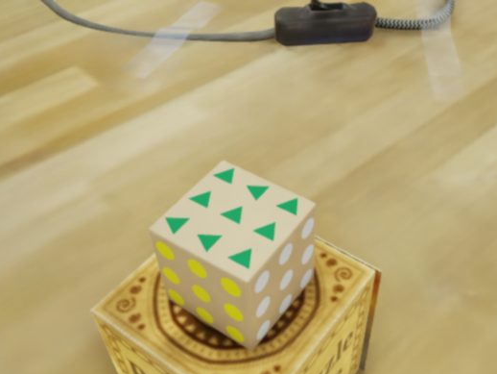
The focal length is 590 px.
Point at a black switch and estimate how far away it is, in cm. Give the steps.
Location: (291, 25)
Edge pixels: (274, 26), (376, 20)
Span in the image = sqrt((376 - 274)^2 + (26 - 20)^2) = 102 px
Physical span: about 6.1 cm
Depth = focal length * physical span / span in the image = 590 * 6.1 / 102 = 35.3 cm
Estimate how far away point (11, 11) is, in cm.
38.9
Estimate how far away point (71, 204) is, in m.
0.27
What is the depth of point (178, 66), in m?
0.35
